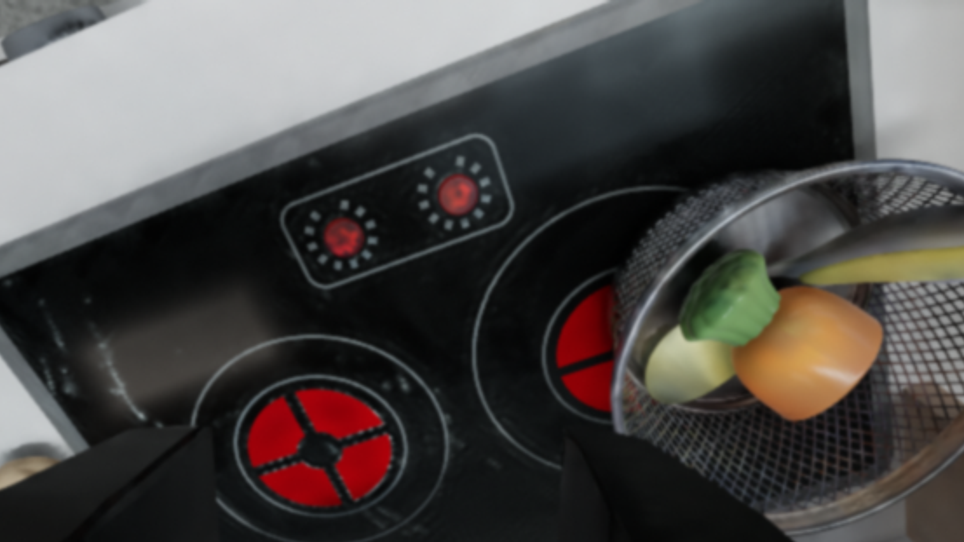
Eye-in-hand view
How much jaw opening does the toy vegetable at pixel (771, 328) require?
That'd be about 1.3 inches.

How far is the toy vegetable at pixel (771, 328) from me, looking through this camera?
Approximately 7.5 inches.

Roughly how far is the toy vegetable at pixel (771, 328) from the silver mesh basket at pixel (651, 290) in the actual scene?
Around 2.1 inches.

